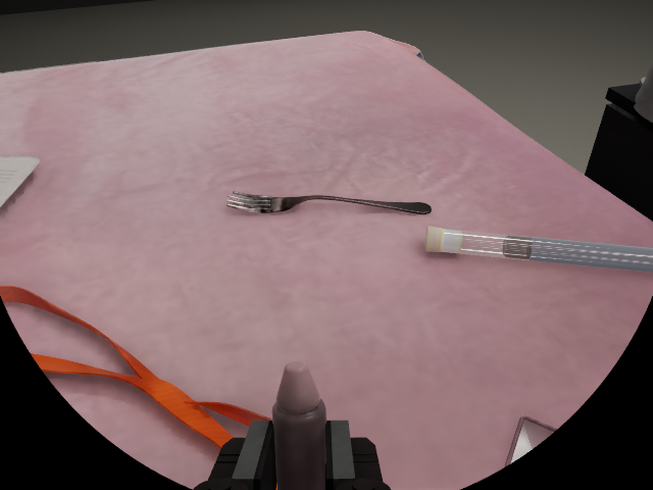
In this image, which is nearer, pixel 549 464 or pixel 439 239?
pixel 549 464

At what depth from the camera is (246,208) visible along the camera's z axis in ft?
1.75

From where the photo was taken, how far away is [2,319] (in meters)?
0.02

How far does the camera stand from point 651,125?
69.1 centimetres

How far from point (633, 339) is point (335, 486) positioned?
0.13 metres

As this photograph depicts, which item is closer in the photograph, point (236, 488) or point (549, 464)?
point (549, 464)

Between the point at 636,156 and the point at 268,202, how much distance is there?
18.06 inches

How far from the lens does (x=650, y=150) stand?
687 mm

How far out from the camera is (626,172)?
28.64 inches

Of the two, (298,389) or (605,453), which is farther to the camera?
(298,389)

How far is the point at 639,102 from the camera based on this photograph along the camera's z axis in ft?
2.30

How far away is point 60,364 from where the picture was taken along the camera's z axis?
15.28 inches

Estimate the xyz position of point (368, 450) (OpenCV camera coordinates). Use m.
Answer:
(0.011, 0.055, 0.158)

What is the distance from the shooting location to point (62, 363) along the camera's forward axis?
1.280 ft

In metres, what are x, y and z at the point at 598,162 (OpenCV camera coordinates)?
(0.355, -0.107, 0.773)

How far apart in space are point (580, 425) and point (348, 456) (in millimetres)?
138
